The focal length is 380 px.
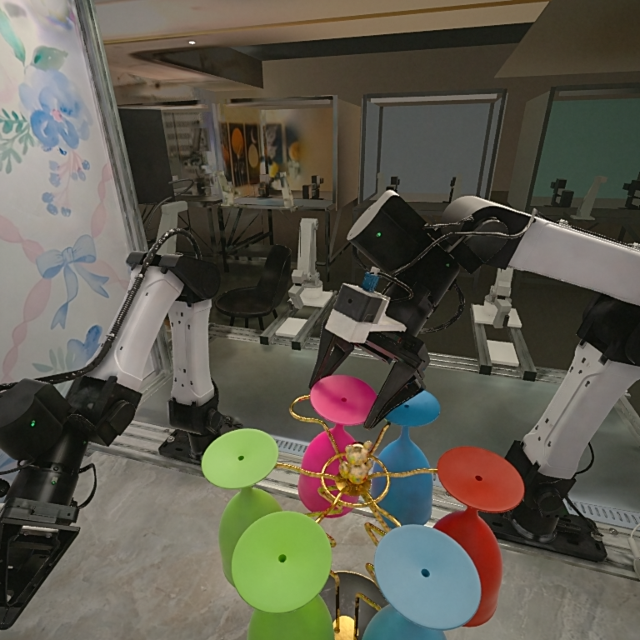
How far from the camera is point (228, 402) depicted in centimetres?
95.2

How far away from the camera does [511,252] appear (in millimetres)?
399

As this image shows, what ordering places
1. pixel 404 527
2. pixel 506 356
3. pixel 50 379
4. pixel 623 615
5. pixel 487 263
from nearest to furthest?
pixel 404 527 < pixel 487 263 < pixel 50 379 < pixel 623 615 < pixel 506 356

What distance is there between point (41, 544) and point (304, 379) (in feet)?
2.375

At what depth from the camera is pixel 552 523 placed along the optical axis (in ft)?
1.936

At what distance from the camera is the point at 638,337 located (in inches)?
17.05

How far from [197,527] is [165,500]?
0.092 metres

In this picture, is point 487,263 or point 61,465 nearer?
point 487,263

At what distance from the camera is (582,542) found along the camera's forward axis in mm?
601

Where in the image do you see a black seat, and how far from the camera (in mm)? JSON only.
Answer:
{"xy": [270, 289], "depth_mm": 2080}

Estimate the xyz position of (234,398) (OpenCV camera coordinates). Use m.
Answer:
(-0.216, 0.199, 0.967)

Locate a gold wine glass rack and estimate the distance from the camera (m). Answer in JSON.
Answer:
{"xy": [360, 454], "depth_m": 0.350}

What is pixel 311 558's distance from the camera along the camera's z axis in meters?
0.287

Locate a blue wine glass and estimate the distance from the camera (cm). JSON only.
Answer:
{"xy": [433, 574], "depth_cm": 27.7}

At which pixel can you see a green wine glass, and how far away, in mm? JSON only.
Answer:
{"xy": [284, 607], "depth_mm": 257}

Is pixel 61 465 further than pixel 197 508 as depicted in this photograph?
No

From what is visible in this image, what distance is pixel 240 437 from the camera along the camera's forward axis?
1.320ft

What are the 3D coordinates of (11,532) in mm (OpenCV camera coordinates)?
(-281, 193, 348)

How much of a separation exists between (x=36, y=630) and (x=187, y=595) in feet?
0.634

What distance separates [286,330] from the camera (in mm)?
1271

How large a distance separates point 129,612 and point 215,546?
13.5 centimetres
